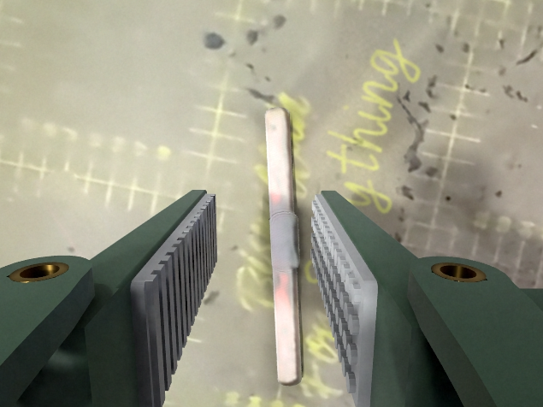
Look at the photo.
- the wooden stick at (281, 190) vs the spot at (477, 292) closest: the spot at (477, 292)
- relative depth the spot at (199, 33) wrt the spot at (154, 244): 0.10 meters
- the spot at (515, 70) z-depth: 0.17 meters
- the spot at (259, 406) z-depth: 0.18 meters
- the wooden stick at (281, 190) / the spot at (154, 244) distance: 0.11 meters
